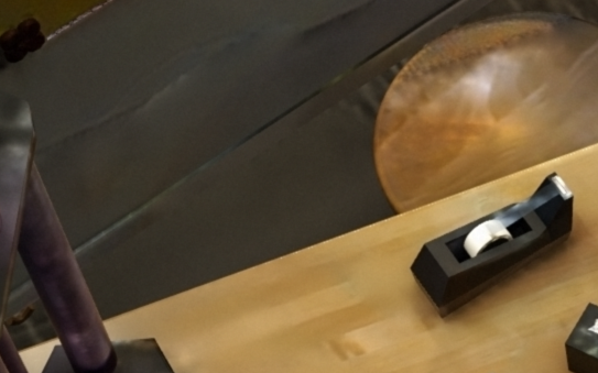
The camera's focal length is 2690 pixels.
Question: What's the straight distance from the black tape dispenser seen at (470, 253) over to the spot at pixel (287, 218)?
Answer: Around 125 cm, point to point.

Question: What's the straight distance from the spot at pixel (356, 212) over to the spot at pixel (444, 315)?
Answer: Around 122 cm, point to point.

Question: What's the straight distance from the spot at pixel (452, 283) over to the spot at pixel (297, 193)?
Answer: Around 129 cm, point to point.

